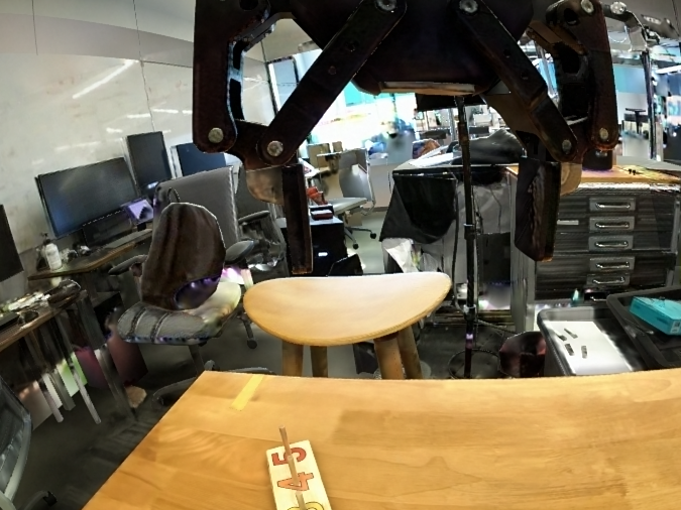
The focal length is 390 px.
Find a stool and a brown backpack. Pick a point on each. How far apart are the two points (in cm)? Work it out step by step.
Stool: pixel (378, 319), depth ≈ 67.3 cm
Brown backpack: pixel (178, 244), depth ≈ 144.5 cm
Gap across the image ≈ 66.4 cm
Depth gap = 144.5 - 67.3 = 77.2 cm
Straight-line distance = sqrt(gap across the image^2 + depth gap^2) = sqrt(66.4^2 + 77.2^2) = 101.8 cm
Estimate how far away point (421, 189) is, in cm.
169.3
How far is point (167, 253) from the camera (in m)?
1.459
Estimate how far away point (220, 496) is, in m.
0.407
